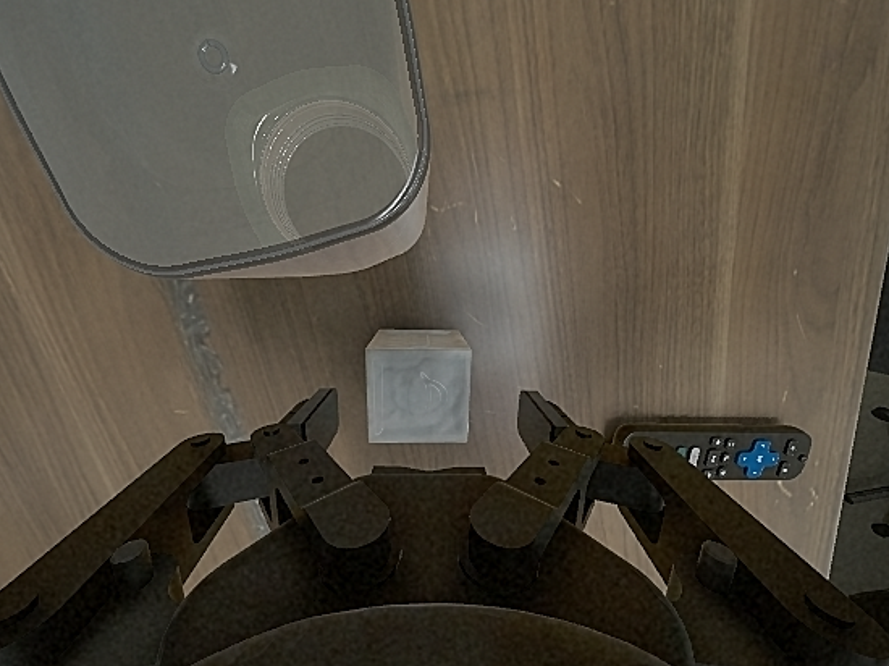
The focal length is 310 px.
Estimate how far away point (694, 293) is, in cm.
20.9
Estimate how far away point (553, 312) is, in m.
0.208
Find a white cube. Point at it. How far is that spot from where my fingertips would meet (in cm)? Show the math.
Where the fingertips would meet: pixel (428, 405), depth ~ 15.1 cm
White cube: pixel (433, 374), depth ~ 15.9 cm
Ahead = object depth - fingertip depth = 15.9 - 15.1 = 0.8 cm
Right of the fingertips ~ 0.3 cm
Down from the fingertips ~ -1.3 cm
Straight-line distance = sqrt(ahead**2 + right**2 + down**2) = sqrt(0.8**2 + 0.3**2 + (-1.3)**2) = 1.6 cm
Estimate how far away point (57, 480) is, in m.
0.221
